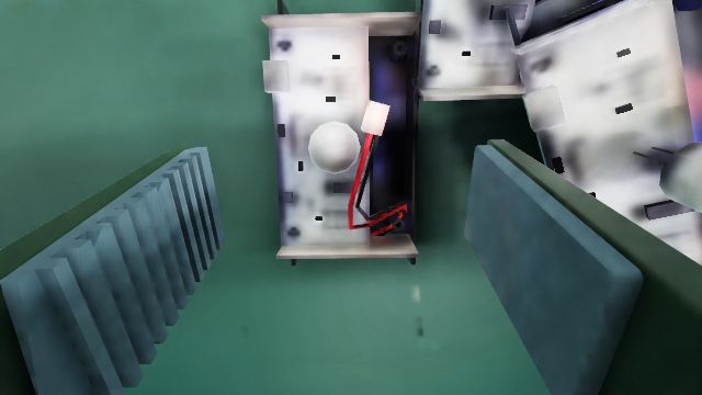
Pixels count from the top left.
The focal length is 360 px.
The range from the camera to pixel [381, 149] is 12.9 cm.
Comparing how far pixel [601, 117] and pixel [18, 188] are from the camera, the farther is pixel [18, 188].
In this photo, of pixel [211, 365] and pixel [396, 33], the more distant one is pixel [211, 365].
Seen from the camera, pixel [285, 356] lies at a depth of 15.3 cm.
